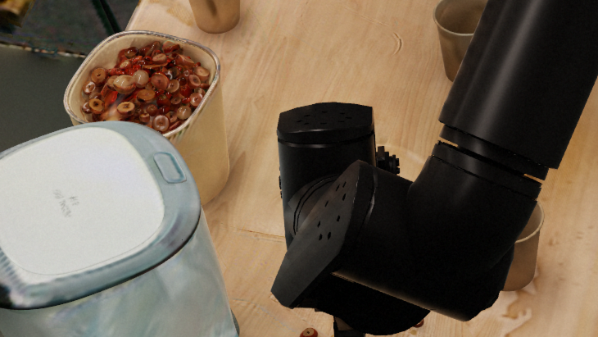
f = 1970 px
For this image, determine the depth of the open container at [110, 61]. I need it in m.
It's about 2.03 m away.
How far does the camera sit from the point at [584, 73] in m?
Its depth is about 1.25 m.
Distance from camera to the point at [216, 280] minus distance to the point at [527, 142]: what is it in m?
0.47 m farther.
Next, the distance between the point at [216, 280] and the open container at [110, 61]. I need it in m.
It's about 0.40 m.
